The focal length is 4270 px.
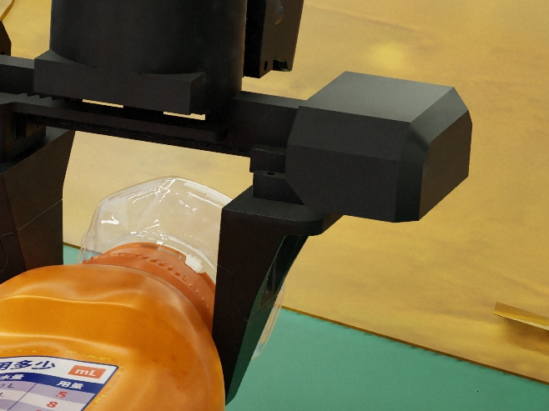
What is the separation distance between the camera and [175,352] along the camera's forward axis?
120.9 cm

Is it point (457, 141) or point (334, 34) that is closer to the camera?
point (457, 141)

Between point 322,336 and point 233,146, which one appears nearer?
point 233,146

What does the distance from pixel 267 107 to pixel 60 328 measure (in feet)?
0.294

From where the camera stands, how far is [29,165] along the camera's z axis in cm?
126.3

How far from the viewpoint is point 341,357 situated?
147.6 cm

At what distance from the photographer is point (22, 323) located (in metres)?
1.218

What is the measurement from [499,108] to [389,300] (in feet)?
0.508

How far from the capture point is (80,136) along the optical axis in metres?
1.580

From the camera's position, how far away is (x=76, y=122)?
126.1 centimetres

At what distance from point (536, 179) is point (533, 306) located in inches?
3.55

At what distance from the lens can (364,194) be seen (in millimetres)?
1207

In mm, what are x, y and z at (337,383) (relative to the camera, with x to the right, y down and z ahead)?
(22, 61, 1461)

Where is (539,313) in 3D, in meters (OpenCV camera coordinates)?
(0.094, 0.038, 1.515)

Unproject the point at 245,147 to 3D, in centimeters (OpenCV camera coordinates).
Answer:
(-0.8, -1.7, 124.4)

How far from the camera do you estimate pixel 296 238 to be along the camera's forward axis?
1261 millimetres

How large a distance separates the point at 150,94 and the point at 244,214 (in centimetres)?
4.4

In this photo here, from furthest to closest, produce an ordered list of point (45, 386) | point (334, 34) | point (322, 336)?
point (334, 34), point (322, 336), point (45, 386)

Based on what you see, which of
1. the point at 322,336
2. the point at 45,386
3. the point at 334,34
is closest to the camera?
the point at 45,386

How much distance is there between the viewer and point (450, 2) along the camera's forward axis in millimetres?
1709

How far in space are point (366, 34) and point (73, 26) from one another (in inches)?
18.03

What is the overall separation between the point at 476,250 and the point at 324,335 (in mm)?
87

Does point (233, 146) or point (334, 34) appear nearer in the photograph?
point (233, 146)
